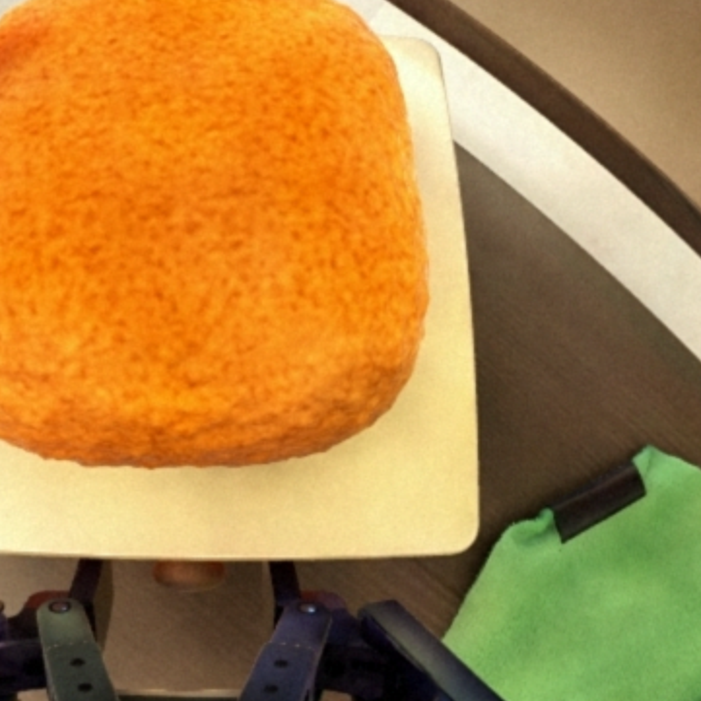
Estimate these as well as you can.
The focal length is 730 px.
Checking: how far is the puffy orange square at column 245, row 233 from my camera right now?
11.5 cm
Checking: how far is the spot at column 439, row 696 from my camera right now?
13.9 cm
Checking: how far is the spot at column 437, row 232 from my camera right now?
19.5 cm
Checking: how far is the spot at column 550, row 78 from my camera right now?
19.6 cm
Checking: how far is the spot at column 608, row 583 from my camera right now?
29.5 cm
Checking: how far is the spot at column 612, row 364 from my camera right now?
32.4 cm
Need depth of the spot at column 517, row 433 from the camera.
30.7 cm
